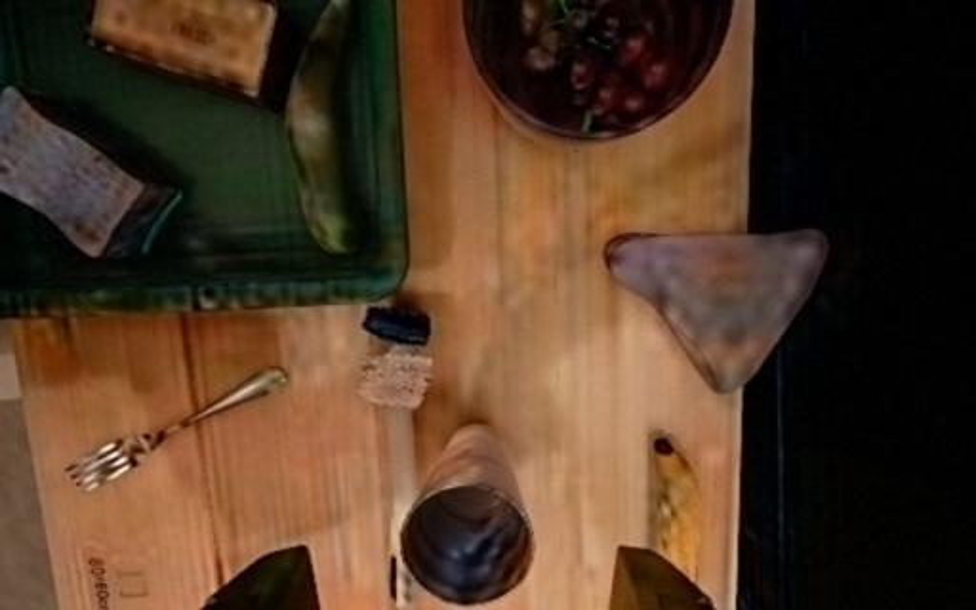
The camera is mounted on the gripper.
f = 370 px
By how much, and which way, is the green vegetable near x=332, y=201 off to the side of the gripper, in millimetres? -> My estimate is 101 mm left.
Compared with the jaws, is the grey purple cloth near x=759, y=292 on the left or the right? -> Right, no doubt.
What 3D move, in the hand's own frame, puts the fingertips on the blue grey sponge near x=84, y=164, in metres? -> The fingertips will meet the blue grey sponge near x=84, y=164 after a gripper-frame move of 0.265 m left, 0.099 m up and 0.202 m forward.
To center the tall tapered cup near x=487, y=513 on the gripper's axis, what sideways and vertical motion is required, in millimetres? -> To center the tall tapered cup near x=487, y=513 on the tool axis, the gripper moves 5 mm right and 139 mm down.
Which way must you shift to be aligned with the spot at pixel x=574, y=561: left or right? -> Should be right.
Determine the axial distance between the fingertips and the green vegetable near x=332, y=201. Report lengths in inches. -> Looks like 7.9 in.
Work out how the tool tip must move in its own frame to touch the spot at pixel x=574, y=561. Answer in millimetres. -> In the end effector's frame, the offset from the fingertips to the spot at pixel x=574, y=561 is 79 mm right, 218 mm down and 172 mm forward.
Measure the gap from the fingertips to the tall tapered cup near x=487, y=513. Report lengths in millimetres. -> 202 mm, roughly.
